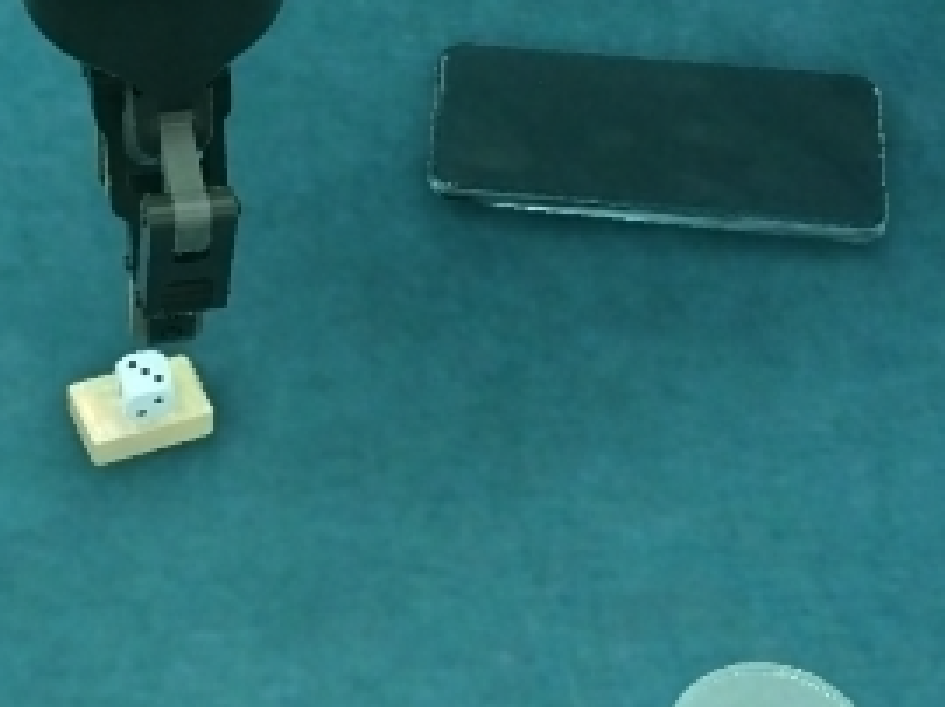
camera to the cream block distance pls

About 90.7cm

Estimate the actual length of the black smartphone.

About 16.3cm

